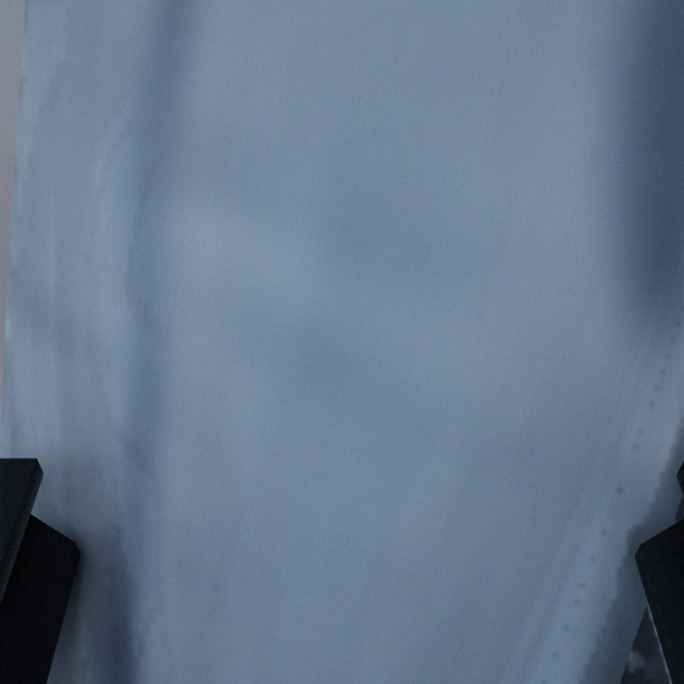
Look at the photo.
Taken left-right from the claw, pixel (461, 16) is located 1.3 centimeters right.
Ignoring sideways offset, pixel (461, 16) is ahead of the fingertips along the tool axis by 3.1 centimeters.
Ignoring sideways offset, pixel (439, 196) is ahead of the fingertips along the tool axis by 1.6 centimeters.
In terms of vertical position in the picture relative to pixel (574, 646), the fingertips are further up.
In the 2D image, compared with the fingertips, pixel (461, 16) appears higher.
